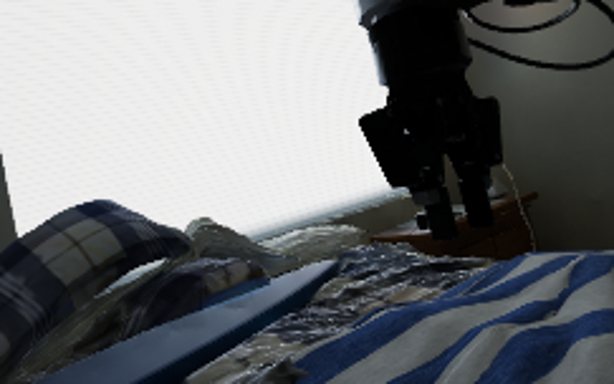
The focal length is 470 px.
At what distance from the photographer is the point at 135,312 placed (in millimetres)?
1153

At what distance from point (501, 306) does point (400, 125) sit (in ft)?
1.183

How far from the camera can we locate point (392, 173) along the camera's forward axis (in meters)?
0.333

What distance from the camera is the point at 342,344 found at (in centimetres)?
60.5

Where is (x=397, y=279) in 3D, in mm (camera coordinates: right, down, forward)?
(198, 175, 1021)

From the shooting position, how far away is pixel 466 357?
1.523ft

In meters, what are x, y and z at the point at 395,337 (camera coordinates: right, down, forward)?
(0.107, 0.163, 0.573)

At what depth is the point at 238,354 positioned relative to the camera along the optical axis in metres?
0.793

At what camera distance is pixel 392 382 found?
48.8 cm

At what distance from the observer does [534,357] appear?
1.366 feet

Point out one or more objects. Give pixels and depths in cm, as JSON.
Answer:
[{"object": "plaid pillow", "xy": [77, 258], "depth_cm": 119.4}]

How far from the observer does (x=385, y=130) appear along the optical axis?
0.317 meters

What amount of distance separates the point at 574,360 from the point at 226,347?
1.902 feet
